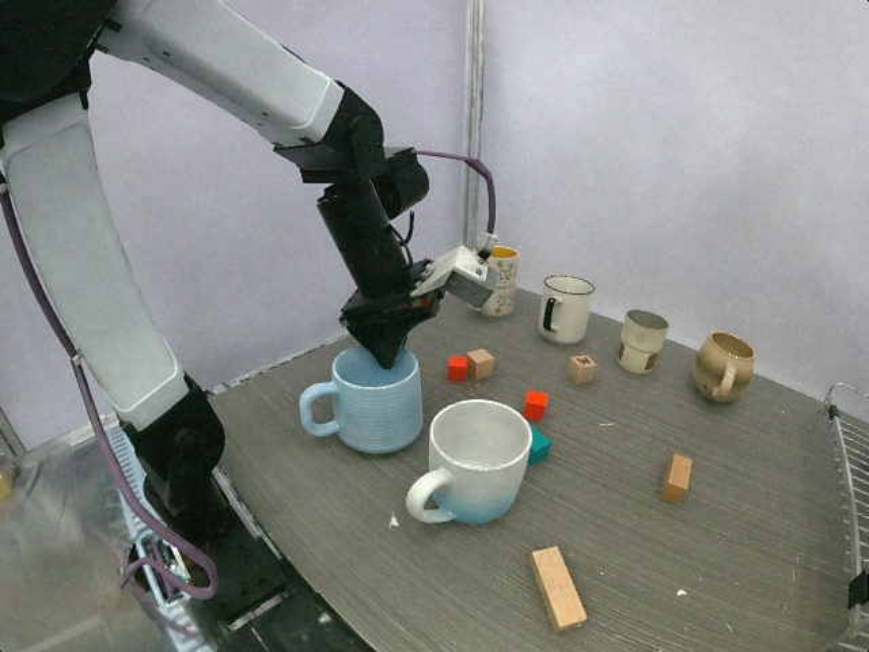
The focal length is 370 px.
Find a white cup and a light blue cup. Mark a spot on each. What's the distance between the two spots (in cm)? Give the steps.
White cup: at (566, 294), depth: about 57.0 cm
Light blue cup: at (376, 423), depth: about 36.2 cm
Gap in the image plane: about 30.7 cm
Depth gap = 57.0 - 36.2 = 20.8 cm
Distance = sqrt(gap in the image plane^2 + depth gap^2) = sqrt(30.7^2 + 20.8^2) = 37.1 cm
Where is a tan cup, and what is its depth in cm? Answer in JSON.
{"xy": [732, 375], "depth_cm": 39.2}
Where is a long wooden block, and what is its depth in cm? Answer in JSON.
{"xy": [561, 607], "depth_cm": 22.0}
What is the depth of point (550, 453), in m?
0.396
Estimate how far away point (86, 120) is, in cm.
10.8
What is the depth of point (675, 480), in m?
0.313
